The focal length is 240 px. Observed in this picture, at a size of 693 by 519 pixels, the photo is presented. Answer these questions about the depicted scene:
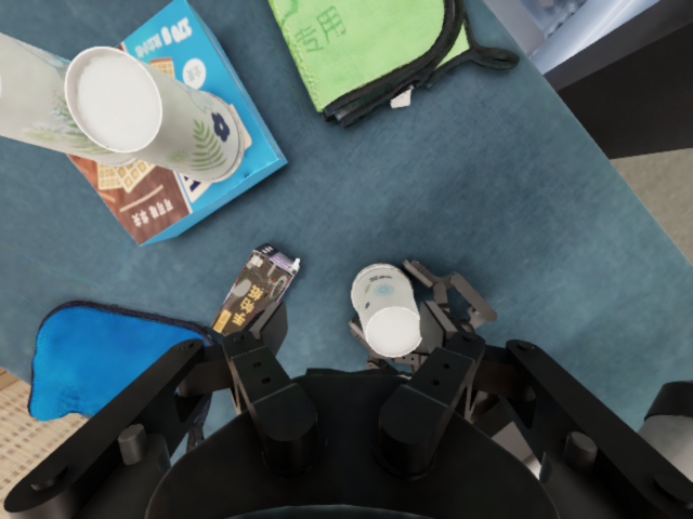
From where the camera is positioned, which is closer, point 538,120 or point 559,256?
point 538,120

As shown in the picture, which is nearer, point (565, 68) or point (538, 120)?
point (538, 120)

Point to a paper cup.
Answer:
(376, 283)

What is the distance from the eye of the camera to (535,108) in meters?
0.242

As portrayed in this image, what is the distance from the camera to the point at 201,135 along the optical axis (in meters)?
0.159

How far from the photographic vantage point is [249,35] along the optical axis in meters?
0.230

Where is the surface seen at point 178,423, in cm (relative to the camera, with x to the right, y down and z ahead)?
(-5.7, 5.6, 8.2)

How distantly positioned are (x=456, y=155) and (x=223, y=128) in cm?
22.0

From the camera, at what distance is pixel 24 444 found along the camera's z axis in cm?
49.6

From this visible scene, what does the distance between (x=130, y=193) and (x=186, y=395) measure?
21.1cm

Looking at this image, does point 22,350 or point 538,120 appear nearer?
point 538,120

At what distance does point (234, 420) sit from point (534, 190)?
32.7cm

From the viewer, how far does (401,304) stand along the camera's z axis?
0.657ft

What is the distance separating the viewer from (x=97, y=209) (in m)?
0.273

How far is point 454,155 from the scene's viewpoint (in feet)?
0.832

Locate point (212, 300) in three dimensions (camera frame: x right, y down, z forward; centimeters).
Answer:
(-16.6, 5.0, 29.9)

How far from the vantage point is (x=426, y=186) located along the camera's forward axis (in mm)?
262

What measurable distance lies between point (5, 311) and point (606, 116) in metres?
0.846
